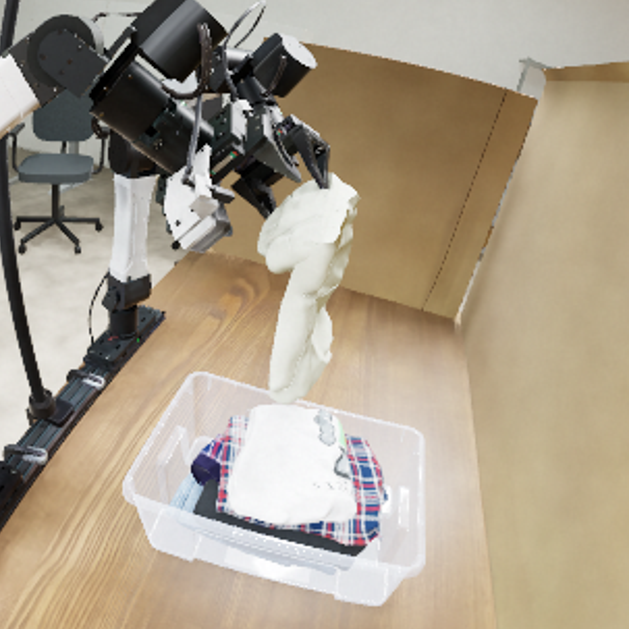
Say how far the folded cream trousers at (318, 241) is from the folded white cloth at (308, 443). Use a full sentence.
The real-world distance between the folded cream trousers at (318, 241) and the folded white cloth at (308, 443) is approximately 31.0 cm.
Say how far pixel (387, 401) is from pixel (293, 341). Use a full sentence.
The real-world distance between pixel (387, 401) and pixel (293, 341) is approximately 53.4 cm.
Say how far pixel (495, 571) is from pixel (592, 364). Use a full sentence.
The real-world distance between pixel (495, 571) and pixel (592, 364) is approximately 37.1 cm.
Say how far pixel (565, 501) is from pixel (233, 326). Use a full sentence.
The real-world distance between pixel (565, 501) and pixel (233, 326) is approximately 83.7 cm.
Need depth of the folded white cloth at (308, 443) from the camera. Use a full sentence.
The z-distance from the camera to the folded white cloth at (308, 443) is 66.0 cm.
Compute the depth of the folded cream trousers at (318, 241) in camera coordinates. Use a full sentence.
The folded cream trousers at (318, 241) lies at roughly 47.2 cm from the camera.
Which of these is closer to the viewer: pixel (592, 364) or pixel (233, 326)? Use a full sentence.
Comparing pixel (592, 364) and pixel (233, 326), the smaller distance from the camera belongs to pixel (592, 364).
